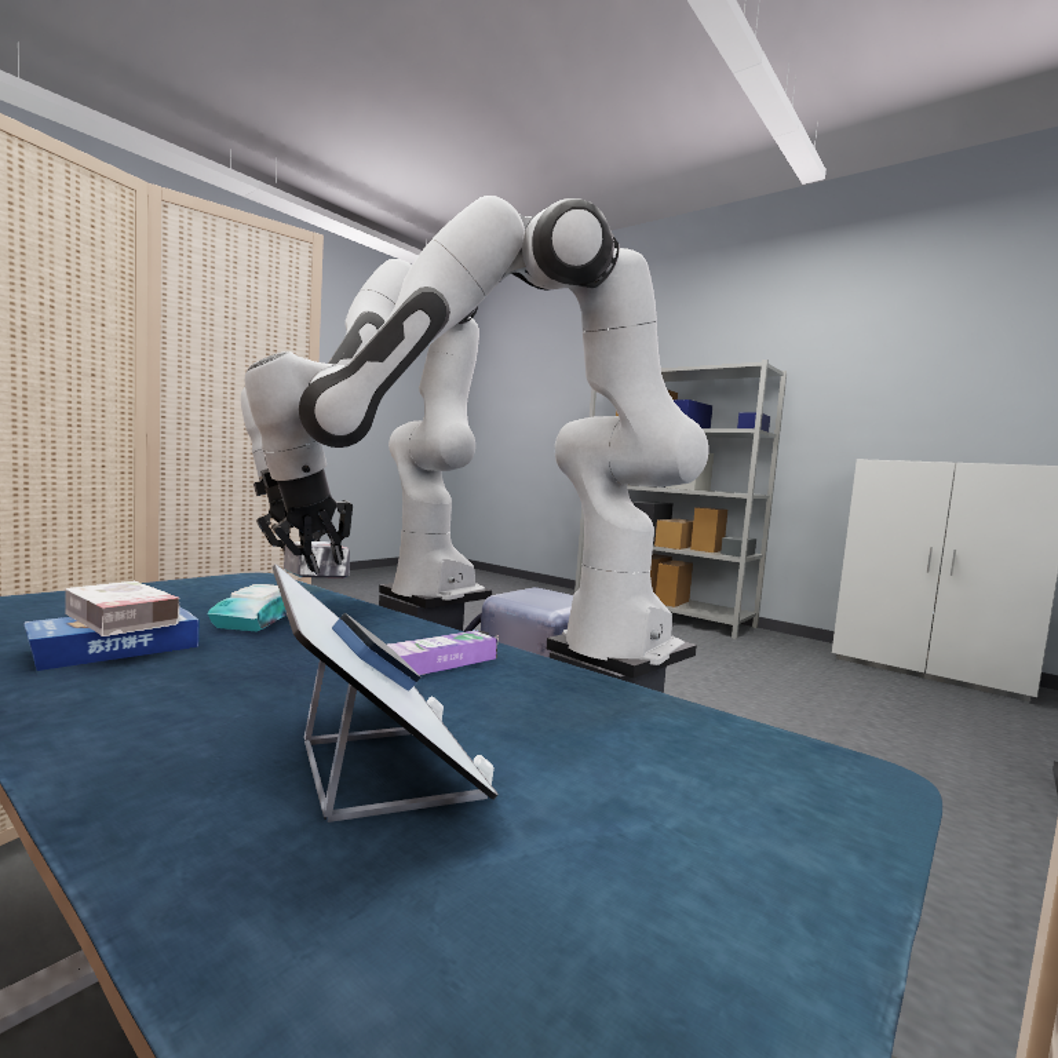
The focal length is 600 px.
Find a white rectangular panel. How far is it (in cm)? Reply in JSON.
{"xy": [309, 633], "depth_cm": 46.4}
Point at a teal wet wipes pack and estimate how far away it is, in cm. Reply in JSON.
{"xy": [245, 616], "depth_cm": 101.5}
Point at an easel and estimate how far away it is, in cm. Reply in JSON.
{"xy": [433, 801], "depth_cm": 53.7}
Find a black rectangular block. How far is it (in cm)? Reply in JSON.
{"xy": [375, 652], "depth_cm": 56.2}
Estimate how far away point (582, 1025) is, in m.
0.334
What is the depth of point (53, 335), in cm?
143.9
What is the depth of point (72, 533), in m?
1.525
